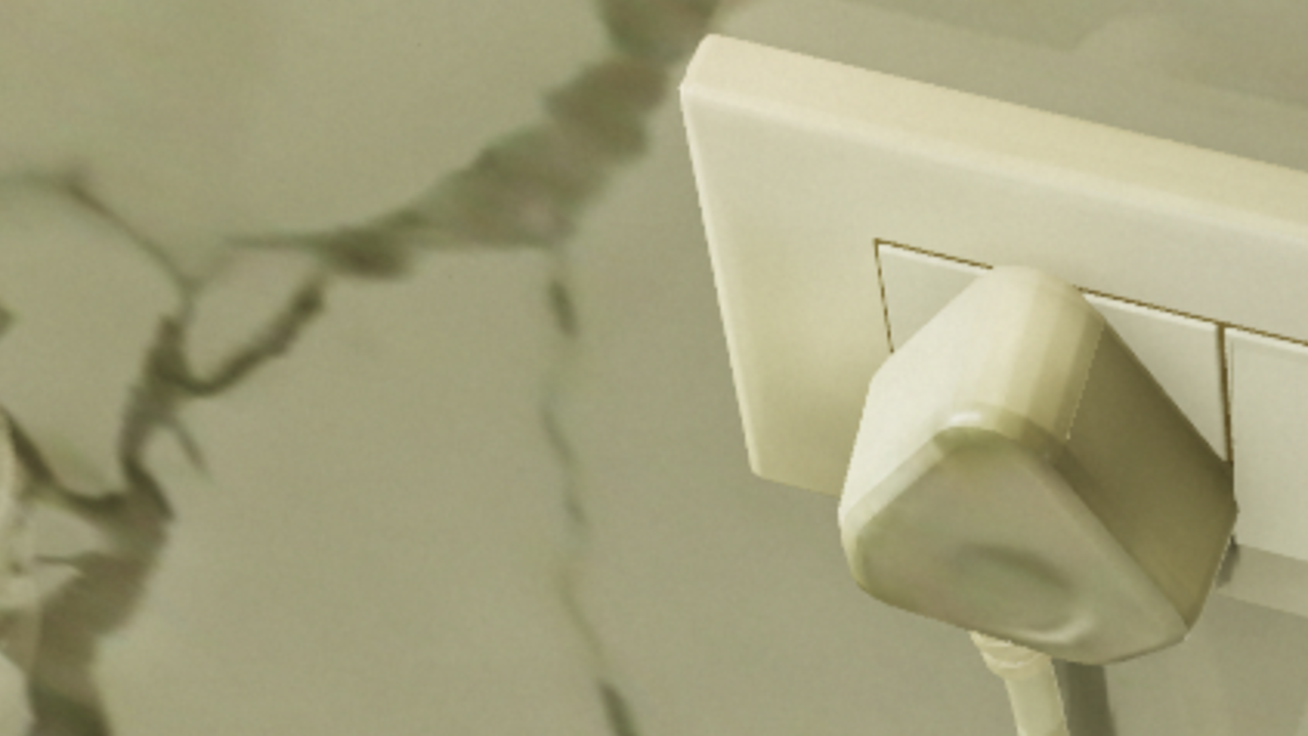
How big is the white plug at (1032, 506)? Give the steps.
Actual span ≈ 5.0 cm
Opposite edges: (894, 354), (1161, 648)
Span in pixels = √((1161 − 894)² + (648 − 354)²) = 397 px
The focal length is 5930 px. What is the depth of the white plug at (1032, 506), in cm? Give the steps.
Distance from the camera = focal length × actual span ÷ span in pixels = 5930 × 5.0 ÷ 397 = 74.7 cm
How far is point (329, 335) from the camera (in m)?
0.839
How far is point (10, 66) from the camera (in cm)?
81.0
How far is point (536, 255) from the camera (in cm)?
79.9
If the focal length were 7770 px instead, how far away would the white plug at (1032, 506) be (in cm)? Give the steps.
Distance from the camera = focal length × actual span ÷ span in pixels = 7770 × 5.0 ÷ 397 = 97.9 cm
